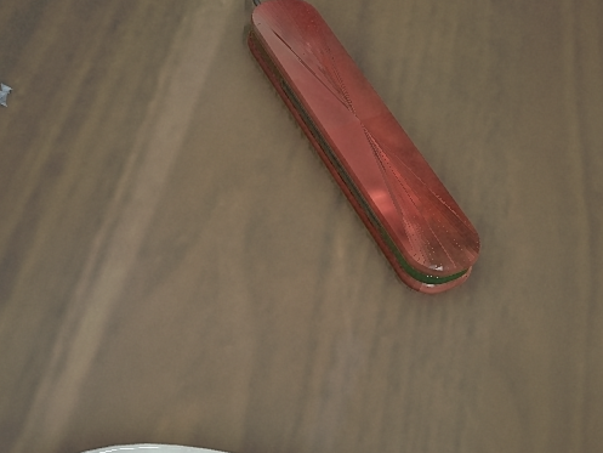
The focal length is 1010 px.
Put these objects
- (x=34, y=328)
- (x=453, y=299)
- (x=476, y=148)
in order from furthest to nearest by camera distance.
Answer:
(x=476, y=148)
(x=453, y=299)
(x=34, y=328)

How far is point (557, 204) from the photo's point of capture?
0.824 feet

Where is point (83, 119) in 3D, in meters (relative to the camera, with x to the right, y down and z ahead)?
(-0.053, -0.026, 0.244)

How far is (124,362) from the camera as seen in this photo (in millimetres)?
207

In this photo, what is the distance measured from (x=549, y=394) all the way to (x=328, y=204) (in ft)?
0.219

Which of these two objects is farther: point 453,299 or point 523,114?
point 523,114

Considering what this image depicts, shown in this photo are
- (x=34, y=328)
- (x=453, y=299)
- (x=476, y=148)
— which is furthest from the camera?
(x=476, y=148)

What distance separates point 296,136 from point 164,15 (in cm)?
5.3

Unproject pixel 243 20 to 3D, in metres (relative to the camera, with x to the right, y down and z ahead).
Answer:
(-0.016, -0.056, 0.274)

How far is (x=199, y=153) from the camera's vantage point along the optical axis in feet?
0.798

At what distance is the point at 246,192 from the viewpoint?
23.8 cm

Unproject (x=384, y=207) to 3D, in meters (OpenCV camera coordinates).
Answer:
(0.019, -0.004, 0.228)

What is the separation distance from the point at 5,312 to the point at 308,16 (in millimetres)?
110

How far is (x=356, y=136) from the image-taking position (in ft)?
0.788

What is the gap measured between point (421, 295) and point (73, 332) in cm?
7.7

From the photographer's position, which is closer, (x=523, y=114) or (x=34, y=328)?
(x=34, y=328)

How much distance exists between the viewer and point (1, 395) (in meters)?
0.198

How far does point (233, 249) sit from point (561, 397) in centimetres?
7.9

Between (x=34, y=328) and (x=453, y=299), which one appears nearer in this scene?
(x=34, y=328)

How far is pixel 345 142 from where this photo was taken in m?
0.238

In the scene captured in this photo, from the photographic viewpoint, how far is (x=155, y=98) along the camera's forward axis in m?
0.252

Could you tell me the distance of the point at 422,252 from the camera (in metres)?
0.222
